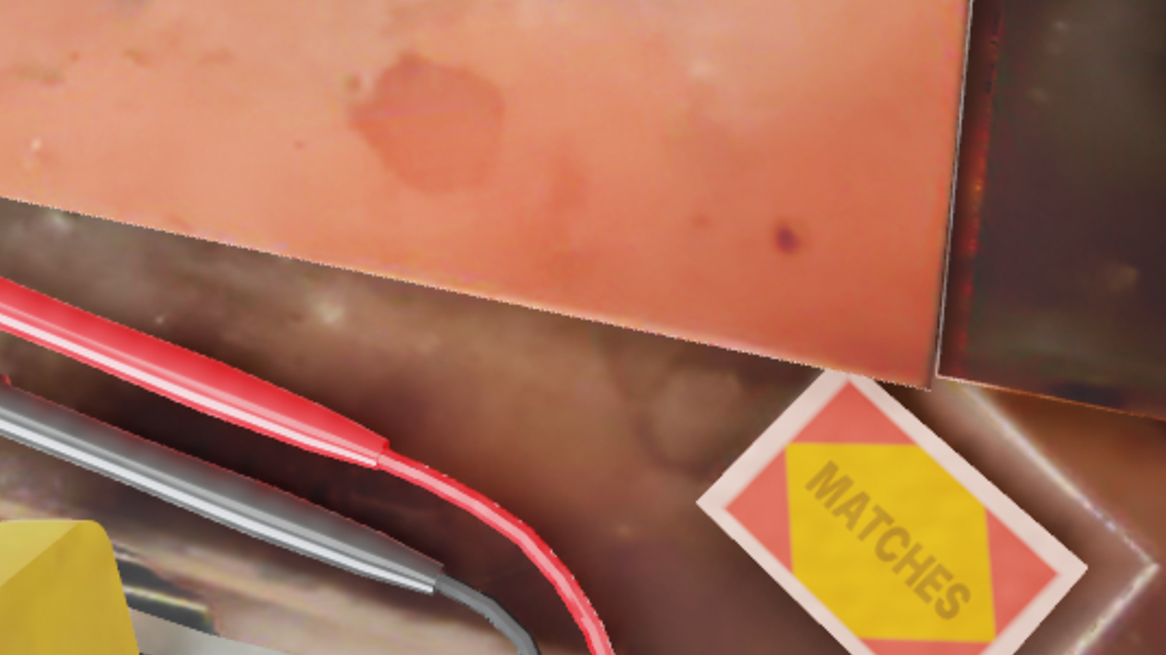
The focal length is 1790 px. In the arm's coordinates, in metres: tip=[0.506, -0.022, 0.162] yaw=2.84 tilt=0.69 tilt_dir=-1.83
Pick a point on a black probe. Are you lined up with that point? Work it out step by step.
Black probe: pixel (118, 462)
Where the gripper would land if lowered vertically: (845, 479)
Error right in the picture ≈ -0.121 m
Error up in the picture ≈ 0.002 m
Picture right, in the arm's axes = (cos(yaw), sin(yaw)) = (cos(2.84), sin(2.84)) = (-0.955, 0.297)
Picture up, in the arm's axes = (-sin(yaw), cos(yaw)) = (-0.297, -0.955)
Move = error right × picture right + error up × picture up = -0.121 × (-0.955, 0.297) + 0.002 × (-0.297, -0.955) = (0.115, -0.038) m
New position = tip + move = (0.506, -0.022) + (0.115, -0.038) = (0.621, -0.060) m
Distance to move = √(0.115² + (-0.038)²) = 0.121 m
Lined up (within 0.02 m)? 0.121 ≥ 0.02, so no
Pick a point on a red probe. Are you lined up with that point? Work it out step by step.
Red probe: pixel (162, 373)
Where the gripper would land if lowered vertically: (845, 479)
Error right in the picture ≈ -0.114 m
Error up in the picture ≈ 0.017 m
Picture right, in the arm's axes = (cos(yaw), sin(yaw)) = (cos(2.84), sin(2.84)) = (-0.955, 0.297)
Picture up, in the arm's axes = (-sin(yaw), cos(yaw)) = (-0.297, -0.955)
Move = error right × picture right + error up × picture up = -0.114 × (-0.955, 0.297) + 0.017 × (-0.297, -0.955) = (0.104, -0.050) m
New position = tip + move = (0.506, -0.022) + (0.104, -0.050) = (0.610, -0.072) m
Distance to move = √(0.104² + (-0.050)²) = 0.115 m
Lined up (within 0.02 m)? 0.115 ≥ 0.02, so no
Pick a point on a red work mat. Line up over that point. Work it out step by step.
Red work mat: pixel (525, 81)
Where the gripper would land if lowered vertically: (845, 479)
Error right in the picture ≈ -0.051 m
Error up in the picture ≈ 0.063 m
Picture right, in the arm's axes = (cos(yaw), sin(yaw)) = (cos(2.84), sin(2.84)) = (-0.955, 0.297)
Picture up, in the arm's axes = (-sin(yaw), cos(yaw)) = (-0.297, -0.955)
Move = error right × picture right + error up × picture up = -0.051 × (-0.955, 0.297) + 0.063 × (-0.297, -0.955) = (0.030, -0.075) m
New position = tip + move = (0.506, -0.022) + (0.030, -0.075) = (0.536, -0.097) m
Distance to move = √(0.030² + (-0.075)²) = 0.081 m
Lined up already (within 0.02 m)? 0.081 ≥ 0.02, so no
